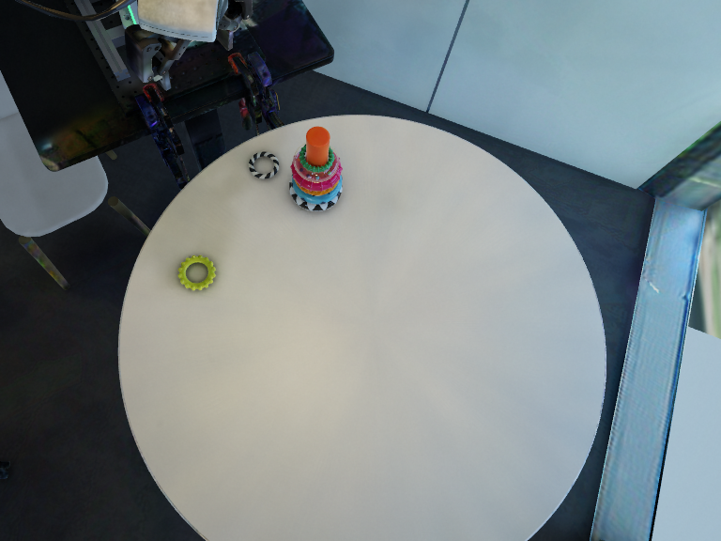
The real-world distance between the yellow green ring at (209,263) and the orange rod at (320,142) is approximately 31.1cm.
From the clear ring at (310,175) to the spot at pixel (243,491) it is 55.4cm.
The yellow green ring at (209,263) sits 103.3cm from the camera.
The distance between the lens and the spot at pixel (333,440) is 96.7cm.
